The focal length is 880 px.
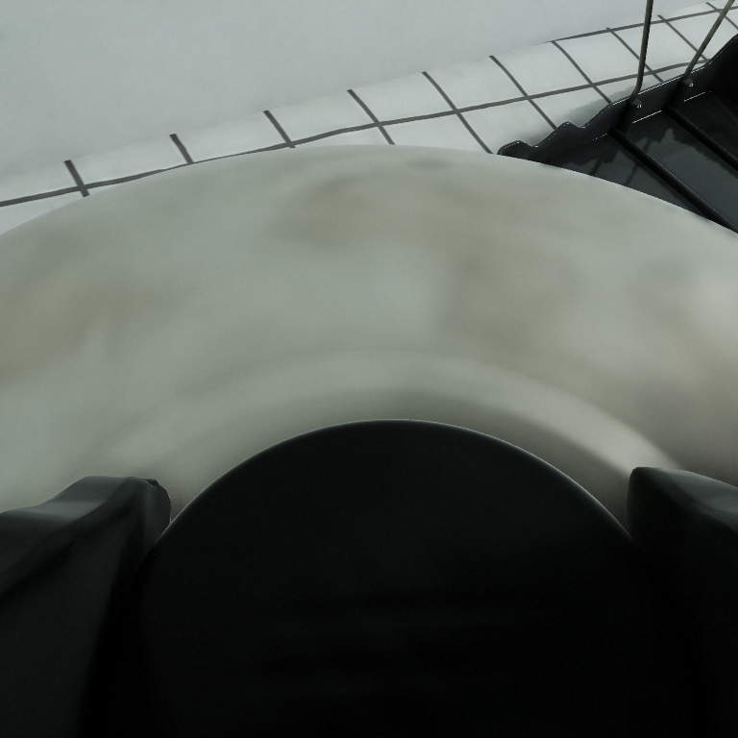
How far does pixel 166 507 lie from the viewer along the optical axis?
69mm

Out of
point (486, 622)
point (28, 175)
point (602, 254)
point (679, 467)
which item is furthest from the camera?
point (28, 175)

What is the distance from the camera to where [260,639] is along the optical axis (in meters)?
0.053

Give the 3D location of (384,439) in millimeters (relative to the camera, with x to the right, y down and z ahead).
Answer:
(1, 5, 61)

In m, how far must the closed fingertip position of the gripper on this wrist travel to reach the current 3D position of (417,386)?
0.031

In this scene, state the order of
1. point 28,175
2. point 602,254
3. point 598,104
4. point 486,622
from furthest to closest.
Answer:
point 598,104 > point 28,175 > point 602,254 > point 486,622

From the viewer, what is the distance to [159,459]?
0.094 meters

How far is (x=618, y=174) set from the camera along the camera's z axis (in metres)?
0.434

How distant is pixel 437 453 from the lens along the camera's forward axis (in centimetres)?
6.0

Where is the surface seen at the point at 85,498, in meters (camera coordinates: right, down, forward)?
(-0.020, 0.009, 0.061)

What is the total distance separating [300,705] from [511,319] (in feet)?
0.218

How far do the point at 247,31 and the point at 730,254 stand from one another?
0.293 metres

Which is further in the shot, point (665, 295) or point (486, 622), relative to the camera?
point (665, 295)

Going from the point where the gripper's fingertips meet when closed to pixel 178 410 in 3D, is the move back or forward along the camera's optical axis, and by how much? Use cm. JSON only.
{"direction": "forward", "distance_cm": 2.6}

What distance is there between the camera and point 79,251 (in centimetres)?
11.9

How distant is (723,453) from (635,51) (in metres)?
0.474

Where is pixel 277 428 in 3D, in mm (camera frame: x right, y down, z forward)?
(-10, 6, 96)

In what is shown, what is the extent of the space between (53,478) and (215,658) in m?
0.051

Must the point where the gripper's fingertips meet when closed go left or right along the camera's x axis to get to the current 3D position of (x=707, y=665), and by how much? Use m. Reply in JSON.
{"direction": "right", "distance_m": 0.019}

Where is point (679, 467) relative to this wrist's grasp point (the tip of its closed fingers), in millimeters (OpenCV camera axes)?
(32, -6, 24)

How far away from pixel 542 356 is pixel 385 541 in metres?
0.054

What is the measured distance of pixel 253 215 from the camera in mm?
121

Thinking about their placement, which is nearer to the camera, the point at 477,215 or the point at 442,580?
the point at 442,580

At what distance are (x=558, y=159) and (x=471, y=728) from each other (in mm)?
409

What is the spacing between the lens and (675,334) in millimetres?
109

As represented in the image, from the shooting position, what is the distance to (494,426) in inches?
3.81

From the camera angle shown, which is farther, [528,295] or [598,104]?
[598,104]
